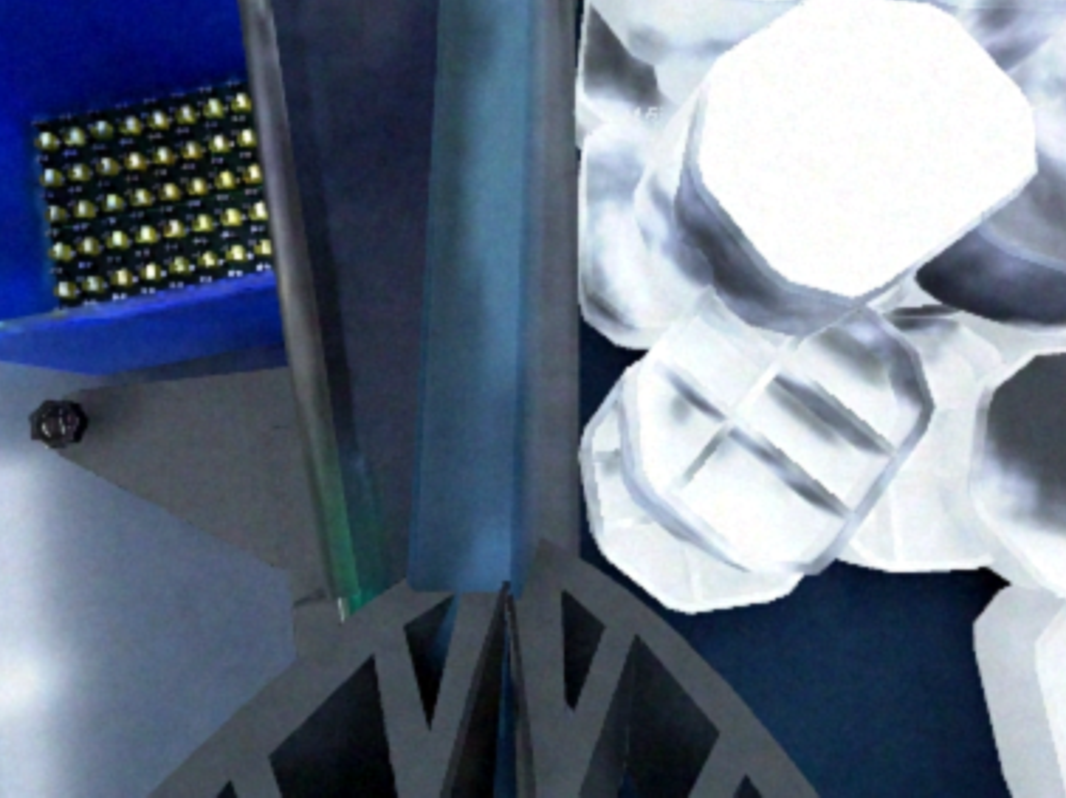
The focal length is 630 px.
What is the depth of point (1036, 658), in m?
0.11
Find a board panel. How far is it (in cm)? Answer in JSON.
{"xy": [91, 176], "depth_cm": 86.1}
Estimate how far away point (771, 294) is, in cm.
8.4
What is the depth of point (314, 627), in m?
0.74
